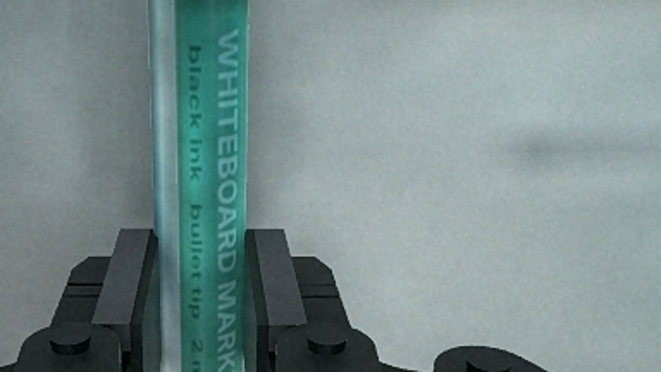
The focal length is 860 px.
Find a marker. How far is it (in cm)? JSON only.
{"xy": [190, 64], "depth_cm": 12.3}
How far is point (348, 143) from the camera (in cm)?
16.1
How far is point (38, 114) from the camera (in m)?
0.16
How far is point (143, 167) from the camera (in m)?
0.16
